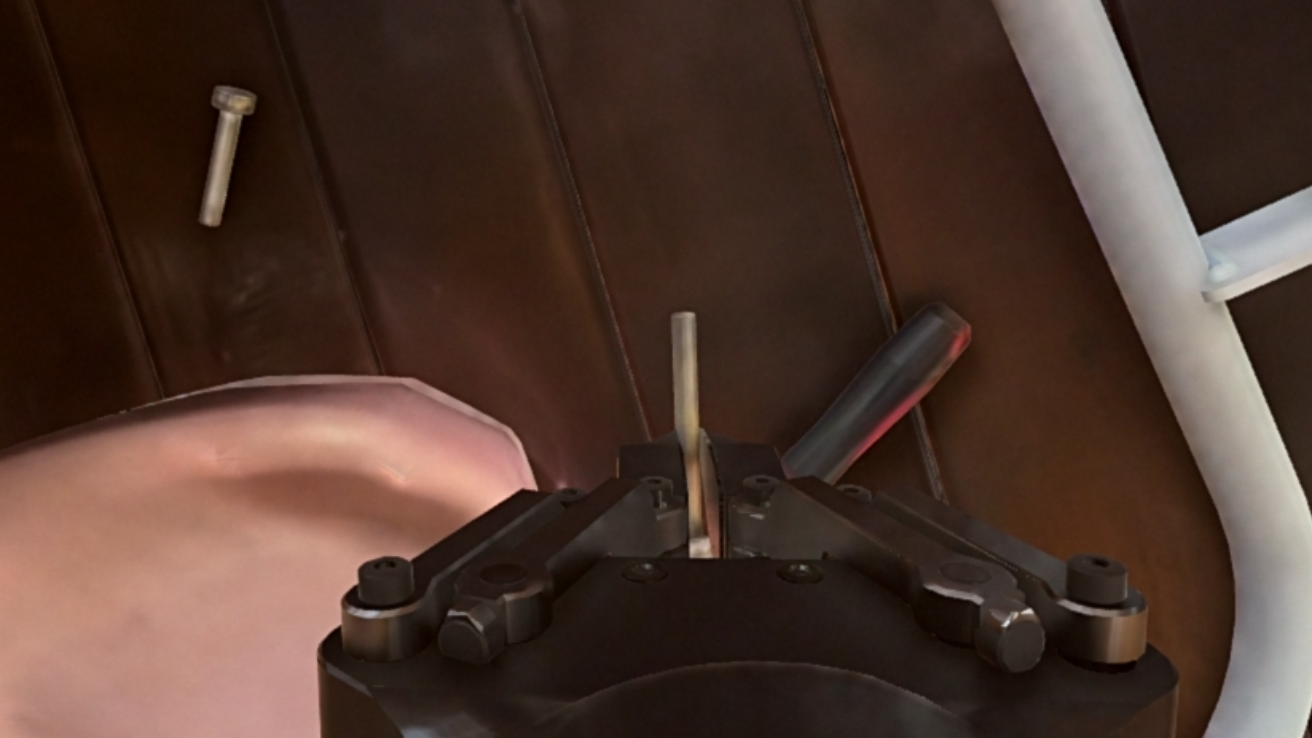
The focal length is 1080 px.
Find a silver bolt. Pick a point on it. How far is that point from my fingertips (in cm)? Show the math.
Where the fingertips would meet: at (687, 437), depth: about 23.4 cm
Silver bolt: at (244, 104), depth: about 32.9 cm
Forward = object depth - fingertip depth = 32.9 - 23.4 = 9.5 cm
Right of the fingertips: about -12.6 cm
Down from the fingertips: about -8.5 cm
Straight-line distance = sqrt(forward^2 + right^2 + down^2) = sqrt(9.5^2 + (-12.6)^2 + (-8.5)^2) = 17.9 cm
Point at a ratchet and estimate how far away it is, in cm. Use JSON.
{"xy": [871, 397], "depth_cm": 29.6}
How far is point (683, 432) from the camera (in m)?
0.227
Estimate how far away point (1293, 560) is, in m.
0.272
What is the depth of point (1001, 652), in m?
0.113
